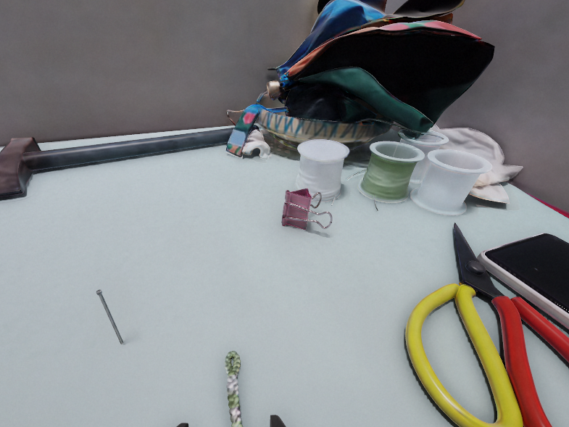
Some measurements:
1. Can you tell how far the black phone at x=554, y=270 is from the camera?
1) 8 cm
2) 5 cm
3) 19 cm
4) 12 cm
3
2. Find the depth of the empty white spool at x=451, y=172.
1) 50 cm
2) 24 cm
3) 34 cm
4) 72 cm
2
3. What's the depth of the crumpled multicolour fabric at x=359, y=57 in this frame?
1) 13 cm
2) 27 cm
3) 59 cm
2
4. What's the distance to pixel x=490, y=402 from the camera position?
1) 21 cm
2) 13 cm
2
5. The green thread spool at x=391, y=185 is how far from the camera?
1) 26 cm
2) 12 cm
1
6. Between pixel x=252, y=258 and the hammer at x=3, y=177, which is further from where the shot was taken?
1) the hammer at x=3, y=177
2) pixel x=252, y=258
1
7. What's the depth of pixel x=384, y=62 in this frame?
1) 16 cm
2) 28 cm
2
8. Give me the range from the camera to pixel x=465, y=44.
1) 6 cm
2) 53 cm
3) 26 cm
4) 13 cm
3
